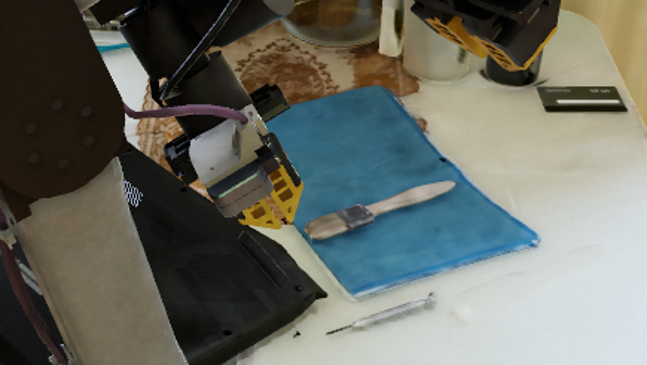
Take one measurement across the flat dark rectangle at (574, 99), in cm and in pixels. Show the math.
Physical size ≈ 8.7 cm
Edge pixels: (540, 99), (621, 99)
Size in the image = 621 − 540 = 81 px
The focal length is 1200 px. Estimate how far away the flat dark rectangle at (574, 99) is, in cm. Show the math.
Depth = focal length × physical size ÷ size in the image = 1200 × 8.7 ÷ 81 = 128.9 cm
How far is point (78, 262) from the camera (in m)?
0.586
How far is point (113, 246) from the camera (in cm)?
59.3
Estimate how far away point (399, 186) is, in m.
1.139
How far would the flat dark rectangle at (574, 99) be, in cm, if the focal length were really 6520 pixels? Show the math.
Depth = focal length × physical size ÷ size in the image = 6520 × 8.7 ÷ 81 = 700.3 cm
